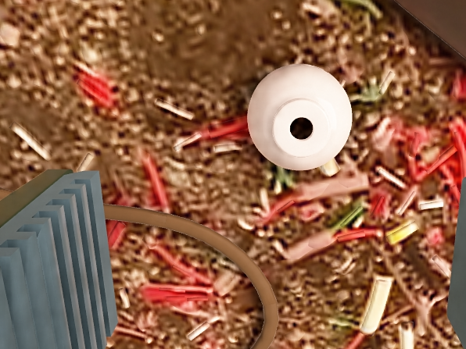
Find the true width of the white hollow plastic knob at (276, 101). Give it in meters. Approx. 0.034 m
